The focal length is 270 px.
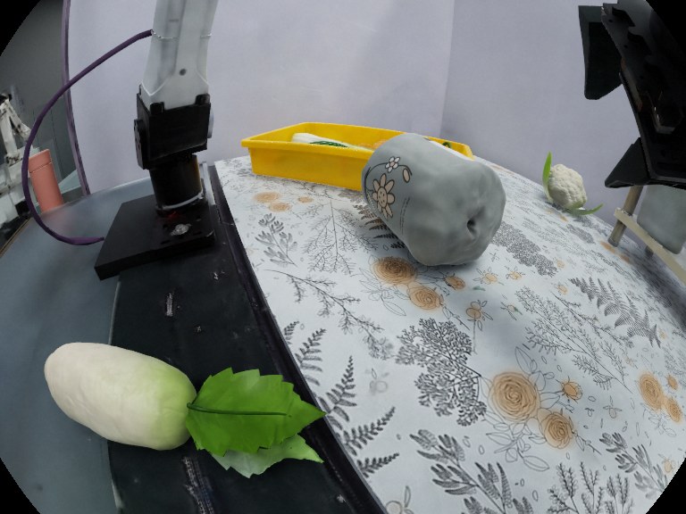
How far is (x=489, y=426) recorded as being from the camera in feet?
0.403

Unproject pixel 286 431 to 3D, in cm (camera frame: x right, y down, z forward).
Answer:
(-2.2, 6.7, 8.9)

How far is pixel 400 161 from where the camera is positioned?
0.763 ft

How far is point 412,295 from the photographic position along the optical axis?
0.711 feet

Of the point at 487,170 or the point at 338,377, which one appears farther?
the point at 487,170

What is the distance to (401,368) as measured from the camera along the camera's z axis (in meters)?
0.160

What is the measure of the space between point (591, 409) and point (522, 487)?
3.49 inches

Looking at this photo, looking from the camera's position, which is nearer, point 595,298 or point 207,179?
point 595,298

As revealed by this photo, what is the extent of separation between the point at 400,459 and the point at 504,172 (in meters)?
0.703

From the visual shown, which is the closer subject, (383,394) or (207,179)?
(383,394)

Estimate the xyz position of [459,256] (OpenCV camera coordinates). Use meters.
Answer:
(0.106, 0.000, 0.234)

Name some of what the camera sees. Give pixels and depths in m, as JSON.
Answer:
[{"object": "white cauliflower", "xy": [557, 181], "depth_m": 0.407}, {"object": "gray paper roll", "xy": [444, 183], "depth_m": 0.191}, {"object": "white radish", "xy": [134, 396], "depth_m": 0.085}]

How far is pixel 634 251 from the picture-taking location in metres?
0.324

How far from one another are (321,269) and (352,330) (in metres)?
0.072

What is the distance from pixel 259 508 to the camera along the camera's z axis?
87 mm

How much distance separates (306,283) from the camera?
22.3 cm

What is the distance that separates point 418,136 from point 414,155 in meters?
0.052

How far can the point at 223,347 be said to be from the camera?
166mm
